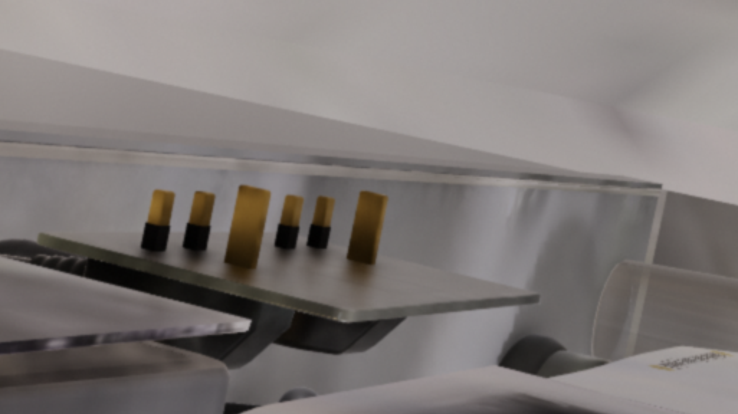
Given pixel (x=97, y=163) and pixel (x=478, y=260), the farther one from the lens is pixel (x=478, y=260).
Out of pixel (x=98, y=315) and pixel (x=448, y=306), the one further from the camera is pixel (x=448, y=306).
From the lens, pixel (x=256, y=200) is about 522mm away.
Straight-line distance, pixel (x=517, y=293) to pixel (x=256, y=200): 104mm.
